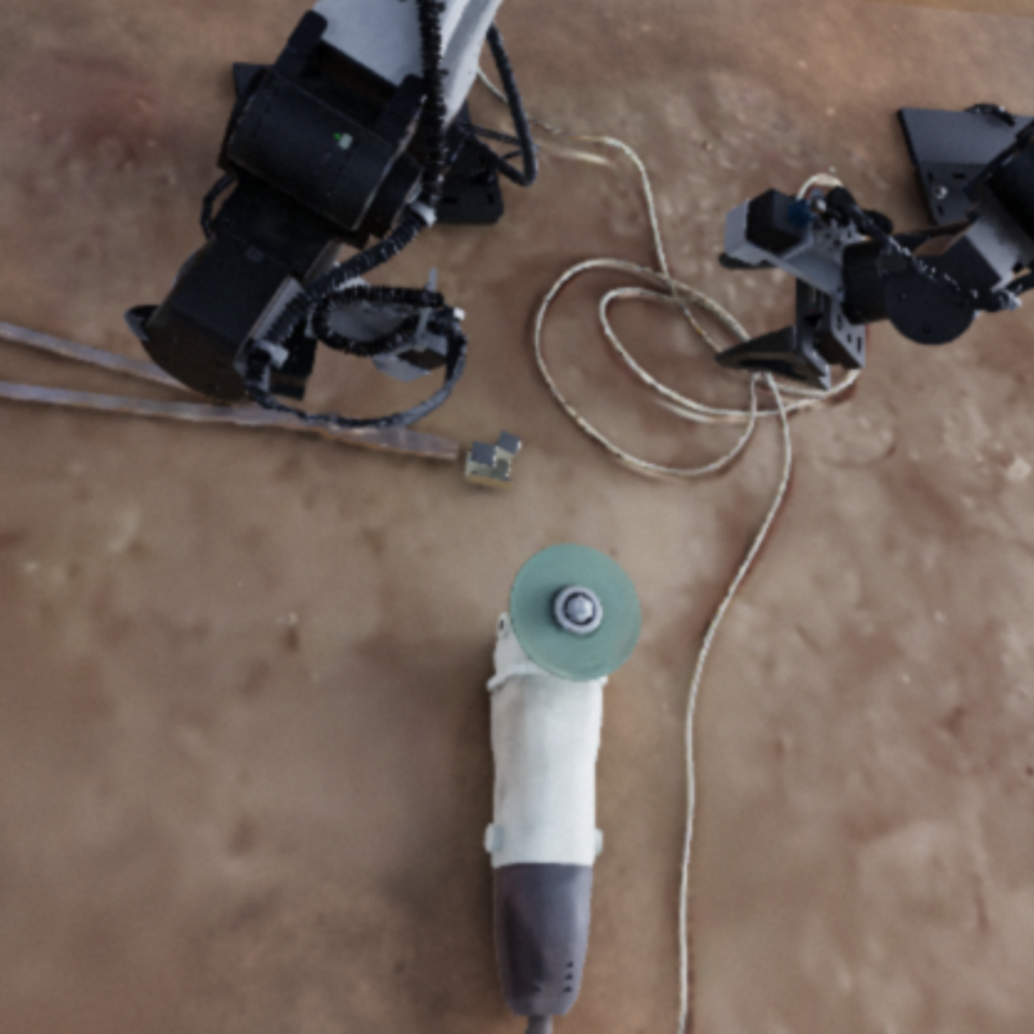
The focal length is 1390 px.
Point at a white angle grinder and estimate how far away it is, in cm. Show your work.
Position in the image: (549, 814)
Opposite edges: (505, 1002), (583, 545)
Size in the image = sqrt((583 - 505)**2 + (1002 - 545)**2) = 464 px
Actual size ~ 28.6 cm
Depth = focal length * actual size / size in the image = 1390 * 28.6 / 464 = 85.7 cm
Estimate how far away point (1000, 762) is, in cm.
110.3
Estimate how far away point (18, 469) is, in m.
0.877
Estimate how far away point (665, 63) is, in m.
1.232
